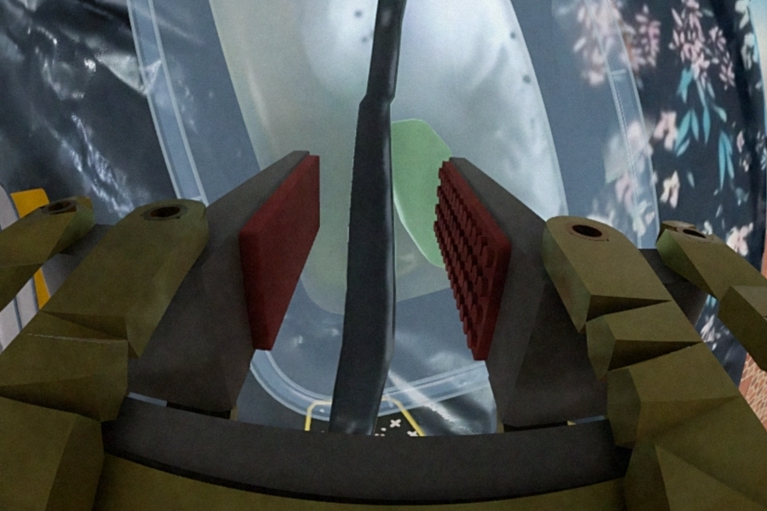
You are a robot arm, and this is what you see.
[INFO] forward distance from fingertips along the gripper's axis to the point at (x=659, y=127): 2 in
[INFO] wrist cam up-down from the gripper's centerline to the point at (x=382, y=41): up 2 in
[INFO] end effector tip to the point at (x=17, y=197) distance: 7 in
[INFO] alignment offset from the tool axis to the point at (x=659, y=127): right 5 in and up 1 in
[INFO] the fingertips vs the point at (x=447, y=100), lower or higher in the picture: lower
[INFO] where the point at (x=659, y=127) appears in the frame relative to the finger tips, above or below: above
